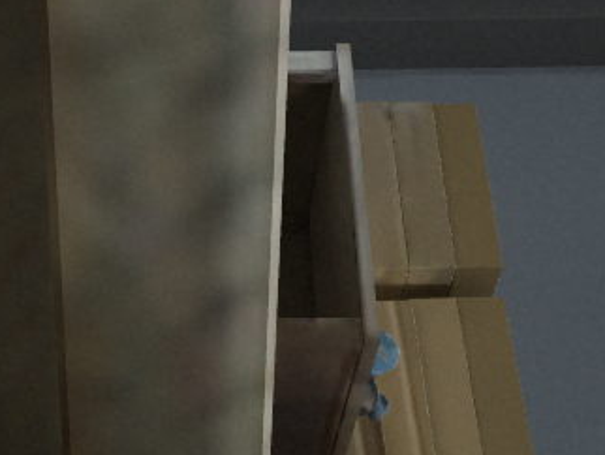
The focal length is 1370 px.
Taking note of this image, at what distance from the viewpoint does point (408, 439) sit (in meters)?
1.91

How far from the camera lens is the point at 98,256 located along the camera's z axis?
0.10 meters

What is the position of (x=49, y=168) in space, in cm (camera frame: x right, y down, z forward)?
(-1.9, -0.4, 10.0)

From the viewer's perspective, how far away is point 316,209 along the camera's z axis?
192.2cm

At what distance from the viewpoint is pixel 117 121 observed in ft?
0.32

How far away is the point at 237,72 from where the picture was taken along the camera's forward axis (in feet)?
0.32

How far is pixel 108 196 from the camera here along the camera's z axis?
10.1cm

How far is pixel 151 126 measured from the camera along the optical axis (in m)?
0.10

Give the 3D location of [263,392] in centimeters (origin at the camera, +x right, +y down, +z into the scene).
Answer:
(-0.3, 1.3, 11.1)

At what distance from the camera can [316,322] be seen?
1.51 metres

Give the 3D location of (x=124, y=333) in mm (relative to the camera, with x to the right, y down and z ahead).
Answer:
(-14, 8, 107)

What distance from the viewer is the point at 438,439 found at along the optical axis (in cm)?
194.1
